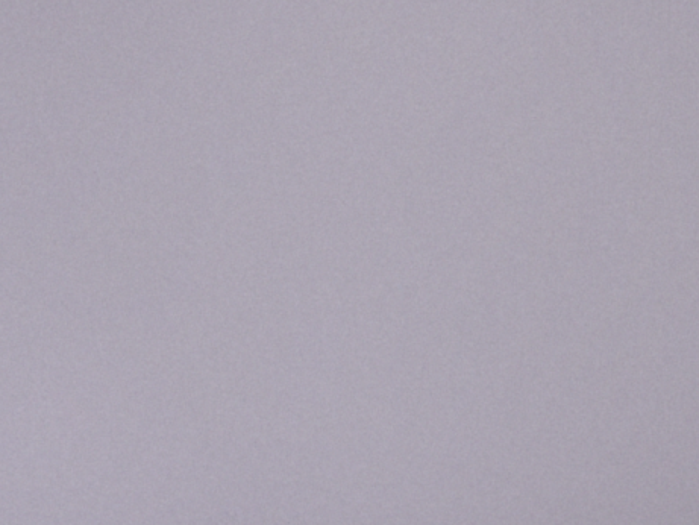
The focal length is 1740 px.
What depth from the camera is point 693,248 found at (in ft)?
2.009

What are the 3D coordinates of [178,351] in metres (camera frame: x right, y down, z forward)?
(-0.067, 0.035, 0.683)

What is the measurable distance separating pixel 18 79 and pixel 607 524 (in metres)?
0.303

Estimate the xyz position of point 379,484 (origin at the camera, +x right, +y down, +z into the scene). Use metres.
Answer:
(0.013, 0.092, 0.722)

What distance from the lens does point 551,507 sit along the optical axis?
0.717 metres

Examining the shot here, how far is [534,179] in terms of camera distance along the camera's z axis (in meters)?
0.601

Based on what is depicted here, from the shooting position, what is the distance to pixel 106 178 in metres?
0.626

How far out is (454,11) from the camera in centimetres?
55.9

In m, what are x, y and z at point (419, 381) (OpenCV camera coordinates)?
(0.027, 0.046, 0.676)

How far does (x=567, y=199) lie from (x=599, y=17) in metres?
0.076

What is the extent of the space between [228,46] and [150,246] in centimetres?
9.9

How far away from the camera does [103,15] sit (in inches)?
22.76

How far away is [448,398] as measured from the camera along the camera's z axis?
26.80 inches

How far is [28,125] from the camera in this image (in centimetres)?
61.4

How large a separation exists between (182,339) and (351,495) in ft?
0.352

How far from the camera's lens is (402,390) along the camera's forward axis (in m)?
0.681
